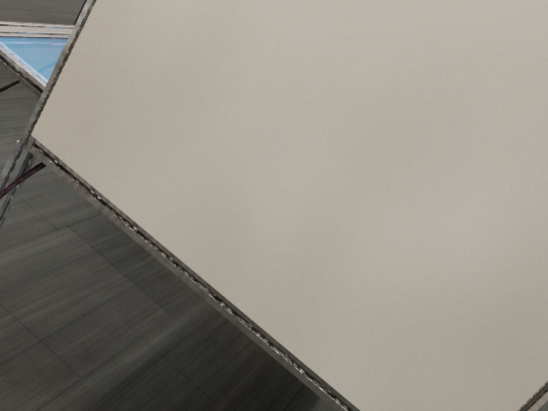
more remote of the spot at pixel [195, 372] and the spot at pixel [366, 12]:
the spot at pixel [195, 372]
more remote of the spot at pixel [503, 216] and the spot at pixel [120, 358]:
the spot at pixel [120, 358]
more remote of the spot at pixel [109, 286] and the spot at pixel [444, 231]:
the spot at pixel [109, 286]
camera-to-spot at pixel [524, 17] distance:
39.7 in
